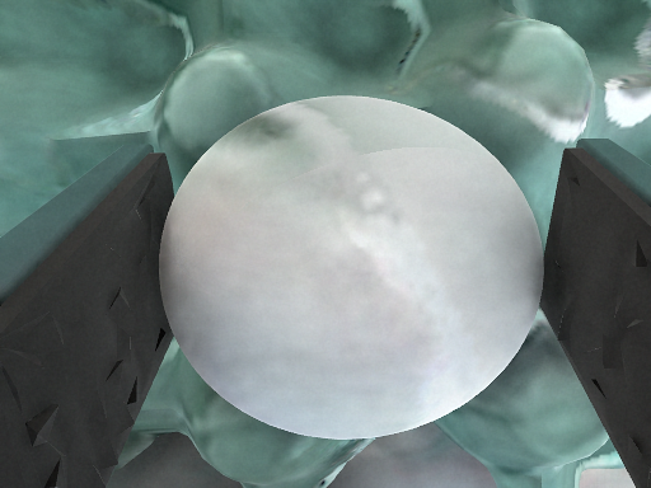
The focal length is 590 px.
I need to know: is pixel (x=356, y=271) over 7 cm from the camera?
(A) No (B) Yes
A
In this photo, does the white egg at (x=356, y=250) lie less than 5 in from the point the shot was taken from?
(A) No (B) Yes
B
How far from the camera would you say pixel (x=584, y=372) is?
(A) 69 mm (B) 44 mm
A
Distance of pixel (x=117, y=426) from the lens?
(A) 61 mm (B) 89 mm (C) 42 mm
A
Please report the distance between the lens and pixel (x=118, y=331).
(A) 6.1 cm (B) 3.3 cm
A
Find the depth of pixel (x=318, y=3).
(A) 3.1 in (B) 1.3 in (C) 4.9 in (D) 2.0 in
C
